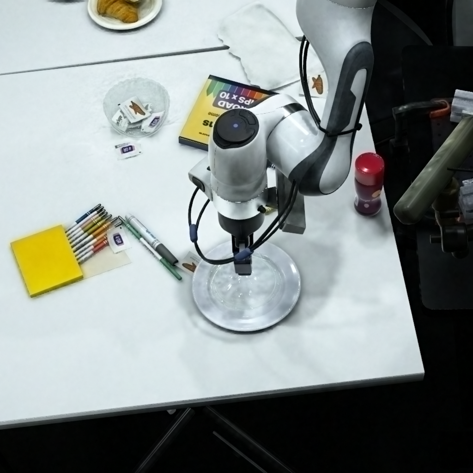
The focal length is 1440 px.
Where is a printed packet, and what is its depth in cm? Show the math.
Position in the image: (118, 240)
Endpoints: (113, 228), (122, 250)
Size in pixels = sqrt((122 - 113)**2 + (250 - 228)**2) = 24 px
Physical size ~ 4.4 cm
Depth = focal length * physical size / size in pixels = 1440 * 4.4 / 24 = 264.0 cm
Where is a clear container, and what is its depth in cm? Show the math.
Position in the image: (142, 86)
Endpoints: (103, 108), (168, 108)
Size in pixels = 168 - 103 = 65 px
Physical size ~ 12.1 cm
Depth = focal length * physical size / size in pixels = 1440 * 12.1 / 65 = 268.1 cm
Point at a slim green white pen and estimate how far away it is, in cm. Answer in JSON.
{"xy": [159, 257], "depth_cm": 249.1}
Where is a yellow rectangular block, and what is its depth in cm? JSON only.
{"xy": [51, 260], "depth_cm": 249.4}
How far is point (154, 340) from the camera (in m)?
2.40
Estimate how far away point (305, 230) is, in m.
2.52
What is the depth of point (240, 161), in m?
2.12
